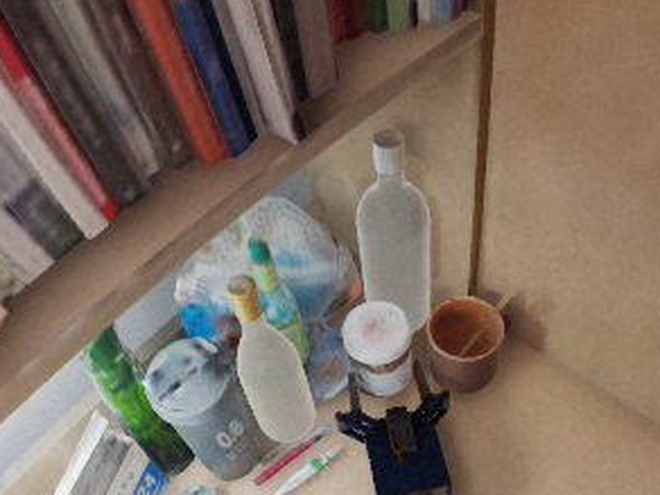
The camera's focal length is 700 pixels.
Depth-wise, the jar located at <367, 376> or the tall bottle located at <263, 344>: which comes first?
1. the tall bottle
2. the jar

1

Which one's further back, the point at <132, 177> or the point at <132, 5>?
1. the point at <132, 5>
2. the point at <132, 177>

2

Is the point at <84, 80> further away from the camera than the point at <98, 426>?
1. Yes
2. No

2

What's the range from the camera to the point at <105, 439>?
1. 737 mm
2. 1265 mm

1

